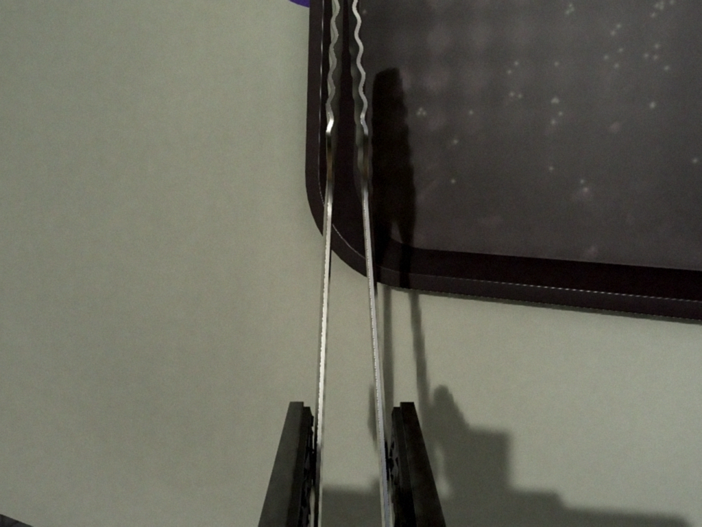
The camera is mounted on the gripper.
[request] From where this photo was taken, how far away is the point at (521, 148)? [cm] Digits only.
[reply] 22.1
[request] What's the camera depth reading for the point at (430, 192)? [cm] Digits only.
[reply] 23.6
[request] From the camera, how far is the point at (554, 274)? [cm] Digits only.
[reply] 21.2
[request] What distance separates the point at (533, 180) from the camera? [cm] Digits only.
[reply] 22.0
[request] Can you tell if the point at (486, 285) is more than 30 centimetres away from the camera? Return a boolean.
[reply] false
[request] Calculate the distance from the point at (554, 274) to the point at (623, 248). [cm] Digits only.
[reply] 2.9
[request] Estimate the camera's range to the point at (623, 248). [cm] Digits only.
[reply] 21.1
